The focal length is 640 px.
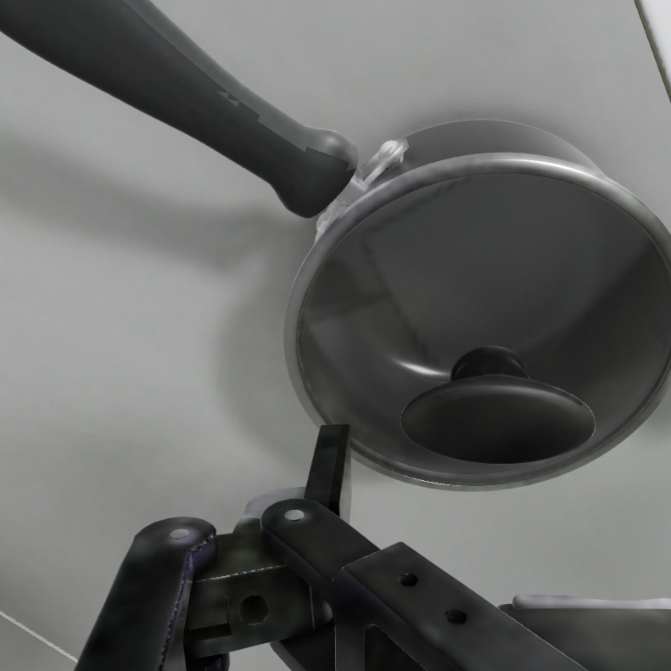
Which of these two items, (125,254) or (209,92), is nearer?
(209,92)

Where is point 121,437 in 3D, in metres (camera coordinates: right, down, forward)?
(-0.129, 0.062, 0.391)

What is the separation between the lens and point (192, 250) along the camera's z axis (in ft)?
1.037

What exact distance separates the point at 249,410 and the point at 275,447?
3.2 cm

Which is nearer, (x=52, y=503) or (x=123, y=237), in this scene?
(x=123, y=237)

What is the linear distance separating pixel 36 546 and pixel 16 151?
29.0 centimetres

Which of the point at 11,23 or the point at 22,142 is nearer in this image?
the point at 11,23

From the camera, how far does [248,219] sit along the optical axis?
0.304m

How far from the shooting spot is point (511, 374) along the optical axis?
0.215 m

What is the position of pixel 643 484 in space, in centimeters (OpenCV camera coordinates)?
(19.0, 9.2, 38.5)

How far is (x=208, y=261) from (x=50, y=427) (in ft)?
0.521

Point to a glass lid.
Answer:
(528, 299)

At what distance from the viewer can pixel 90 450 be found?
0.400 meters

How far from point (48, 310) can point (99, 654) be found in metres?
0.292

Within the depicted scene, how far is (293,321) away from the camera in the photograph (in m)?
0.240

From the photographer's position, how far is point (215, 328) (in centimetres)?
34.1

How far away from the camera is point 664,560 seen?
1.388 feet

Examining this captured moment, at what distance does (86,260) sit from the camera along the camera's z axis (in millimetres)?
324
